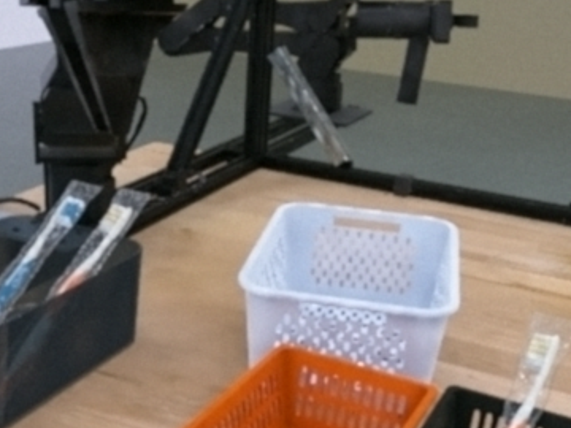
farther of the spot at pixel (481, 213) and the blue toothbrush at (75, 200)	The spot at pixel (481, 213).
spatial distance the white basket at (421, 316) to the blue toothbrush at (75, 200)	0.296 m.
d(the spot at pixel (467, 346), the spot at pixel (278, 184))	0.454 m.
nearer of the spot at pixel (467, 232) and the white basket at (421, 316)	The white basket at (421, 316).
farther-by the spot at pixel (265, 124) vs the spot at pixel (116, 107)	0.689 m.
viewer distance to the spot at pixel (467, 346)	0.721 m.
